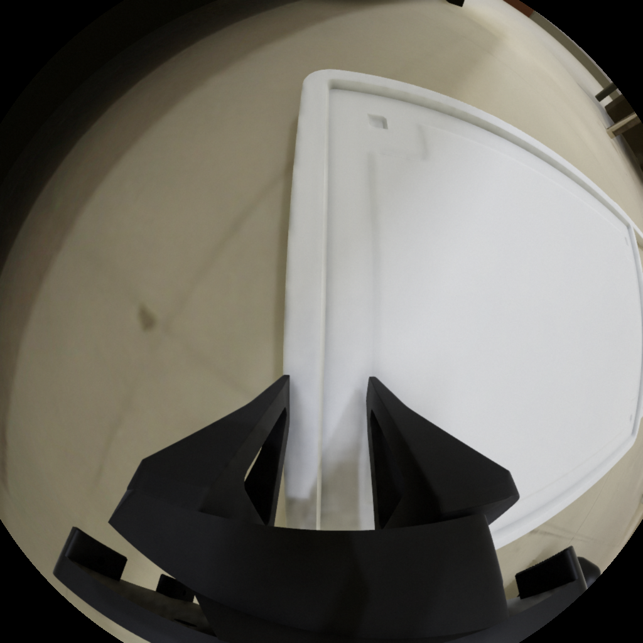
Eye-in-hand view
Hey, which is nearer the camera, pixel (525, 287) or pixel (409, 420)? Tell me briefly.
Pixel (409, 420) is nearer.
Hey, which is nearer the camera, pixel (316, 407) or pixel (527, 401)? Tell me briefly.
Pixel (316, 407) is nearer.
How far does pixel (495, 336) lie from the point of view of this shot? Tell me briefly.
That's 130 millimetres.
Could you estimate how far pixel (483, 302) is from the camera? Tell me briefly.
Close to 130 millimetres.
